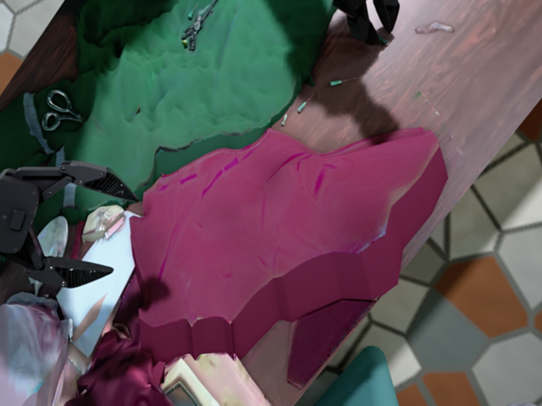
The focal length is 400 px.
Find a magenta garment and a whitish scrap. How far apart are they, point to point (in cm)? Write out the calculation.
Magenta garment: at (289, 247), depth ~ 67.3 cm
Whitish scrap: at (435, 25), depth ~ 68.7 cm
Offset in the image plane ~ 45.2 cm
Depth offset = 68.7 - 67.3 = 1.4 cm
Straight-line distance = sqrt(offset in the image plane**2 + depth offset**2) = sqrt(45.2**2 + 1.4**2) = 45.2 cm
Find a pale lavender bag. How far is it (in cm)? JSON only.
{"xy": [16, 366], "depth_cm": 70.0}
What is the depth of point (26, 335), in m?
0.713
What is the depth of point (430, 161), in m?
0.646
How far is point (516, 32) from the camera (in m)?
0.663
